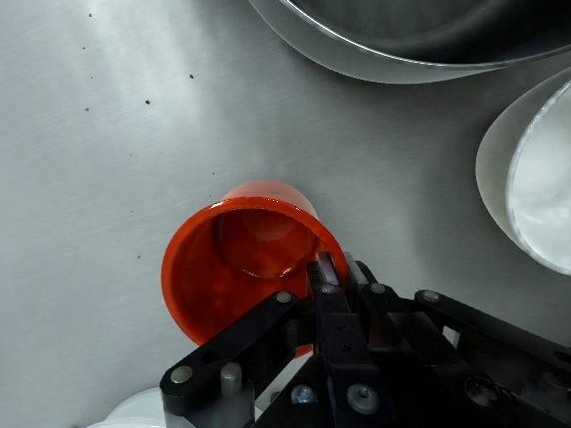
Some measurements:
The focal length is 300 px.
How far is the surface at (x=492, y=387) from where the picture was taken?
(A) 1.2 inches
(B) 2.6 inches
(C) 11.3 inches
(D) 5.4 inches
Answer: (B)
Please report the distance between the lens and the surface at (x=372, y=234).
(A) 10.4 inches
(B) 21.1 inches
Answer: (A)
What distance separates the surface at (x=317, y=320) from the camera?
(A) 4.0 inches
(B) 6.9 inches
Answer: (A)
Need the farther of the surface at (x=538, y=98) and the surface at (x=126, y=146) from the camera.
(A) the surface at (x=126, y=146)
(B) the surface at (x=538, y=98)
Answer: (A)
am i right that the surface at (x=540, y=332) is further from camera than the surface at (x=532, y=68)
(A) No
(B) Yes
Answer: (B)
